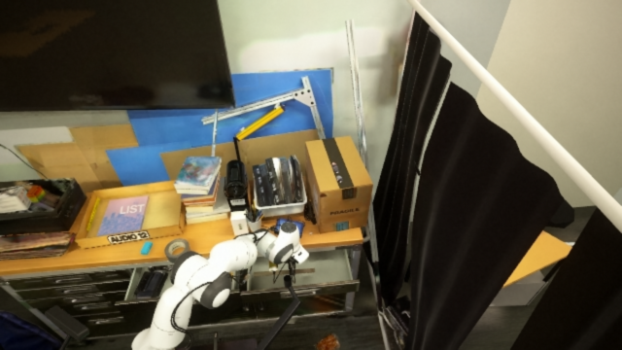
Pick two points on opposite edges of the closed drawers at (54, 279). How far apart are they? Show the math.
Actual span ≈ 59.1 cm
Endpoints: (8, 284), (131, 273)
Span in pixels = √((131 - 8)² + (284 - 273)²) = 123 px
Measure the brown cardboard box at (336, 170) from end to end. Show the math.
Actual span ≈ 48.9 cm
Endpoints: (332, 138), (346, 229)
Span in pixels = √((346 - 332)² + (229 - 138)²) = 92 px
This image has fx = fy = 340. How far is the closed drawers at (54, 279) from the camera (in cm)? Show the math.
Distance from the camera = focal length × actual span / span in pixels = 340 × 59.1 / 123 = 163.4 cm
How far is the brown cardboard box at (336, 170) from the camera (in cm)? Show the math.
Distance from the camera = focal length × actual span / span in pixels = 340 × 48.9 / 92 = 180.7 cm
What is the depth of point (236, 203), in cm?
182.8
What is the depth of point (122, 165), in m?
2.230
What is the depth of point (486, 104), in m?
2.284
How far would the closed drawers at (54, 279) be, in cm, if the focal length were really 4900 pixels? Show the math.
Distance from the camera = focal length × actual span / span in pixels = 4900 × 59.1 / 123 = 2354.4 cm
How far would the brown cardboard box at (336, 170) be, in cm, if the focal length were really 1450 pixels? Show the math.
Distance from the camera = focal length × actual span / span in pixels = 1450 × 48.9 / 92 = 770.7 cm
